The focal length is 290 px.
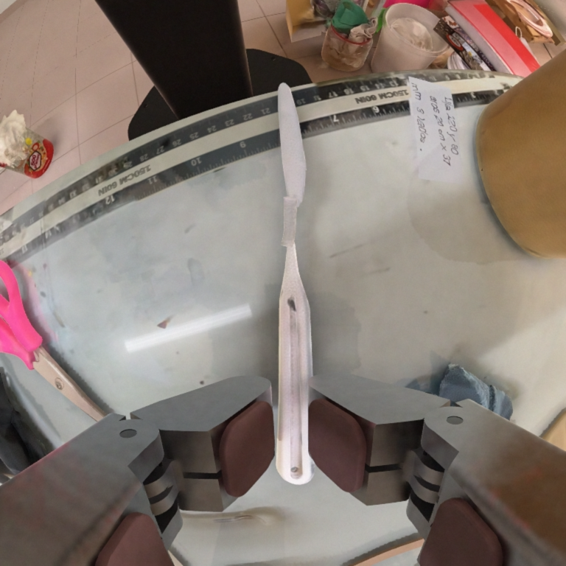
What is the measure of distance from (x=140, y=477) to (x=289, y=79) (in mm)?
844

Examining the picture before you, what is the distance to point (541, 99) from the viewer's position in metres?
0.075

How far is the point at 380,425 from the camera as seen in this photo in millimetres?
71

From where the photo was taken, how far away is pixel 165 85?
1.077 ft

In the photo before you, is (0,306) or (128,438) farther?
(0,306)

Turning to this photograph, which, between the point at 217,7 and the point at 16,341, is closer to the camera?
the point at 16,341

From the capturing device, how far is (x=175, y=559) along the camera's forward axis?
0.143 m

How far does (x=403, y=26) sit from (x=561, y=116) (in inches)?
40.38

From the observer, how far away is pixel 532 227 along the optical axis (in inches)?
4.43

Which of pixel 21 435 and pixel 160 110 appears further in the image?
pixel 160 110

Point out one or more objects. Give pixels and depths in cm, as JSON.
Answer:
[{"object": "wooden sign", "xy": [421, 540], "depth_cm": 14.2}, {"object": "white utensil", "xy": [290, 373], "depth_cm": 11.7}, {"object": "scissors", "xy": [21, 343], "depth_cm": 12.7}]

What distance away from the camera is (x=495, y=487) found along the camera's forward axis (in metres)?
0.035

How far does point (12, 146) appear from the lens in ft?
2.172

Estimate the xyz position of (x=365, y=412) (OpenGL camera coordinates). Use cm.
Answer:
(2.5, -3.8, -7.9)

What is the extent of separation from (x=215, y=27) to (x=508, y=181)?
0.352 metres

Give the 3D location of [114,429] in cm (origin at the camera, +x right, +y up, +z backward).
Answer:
(-4.6, -4.0, -6.4)

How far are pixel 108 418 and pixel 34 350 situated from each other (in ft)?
0.380

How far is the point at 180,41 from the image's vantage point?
25.5 centimetres
